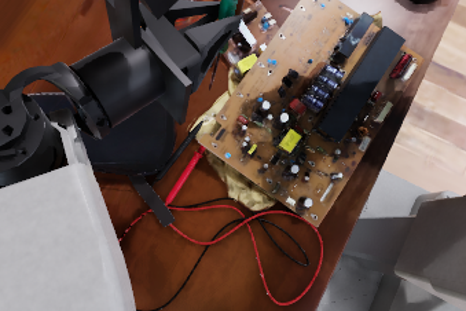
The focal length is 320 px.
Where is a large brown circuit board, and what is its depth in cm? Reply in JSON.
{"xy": [275, 106], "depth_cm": 50.7}
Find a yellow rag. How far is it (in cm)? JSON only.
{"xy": [237, 190], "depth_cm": 49.8}
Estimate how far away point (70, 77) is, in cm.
21.9
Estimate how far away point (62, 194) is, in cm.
19.0
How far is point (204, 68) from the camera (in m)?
0.299
